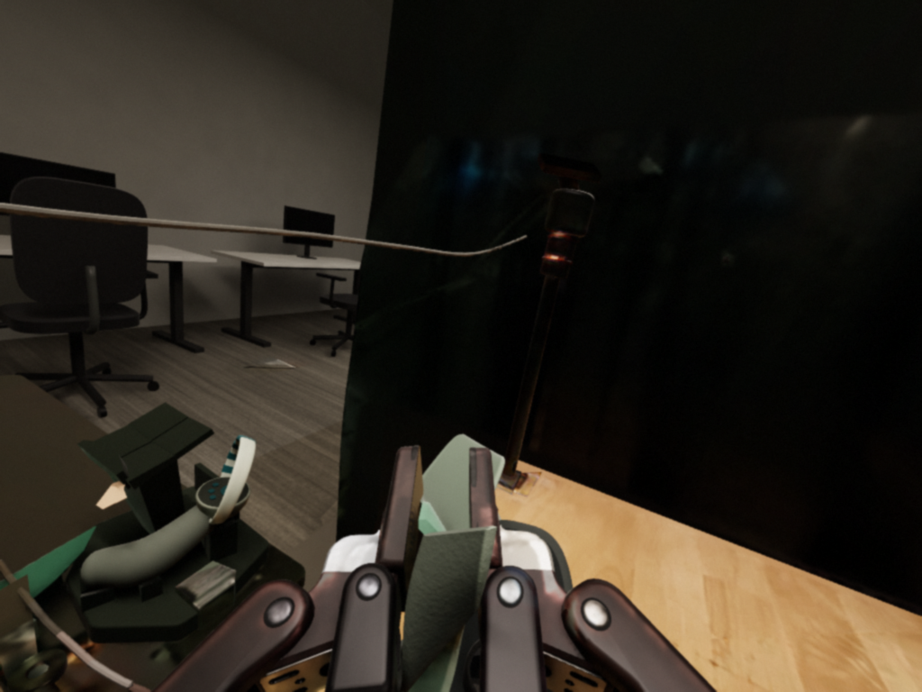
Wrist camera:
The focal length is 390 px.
how much the gripper must go left-right, up-down and front-back for touching the hand controller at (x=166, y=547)? left by 280 mm, down by 264 mm and forward by 138 mm
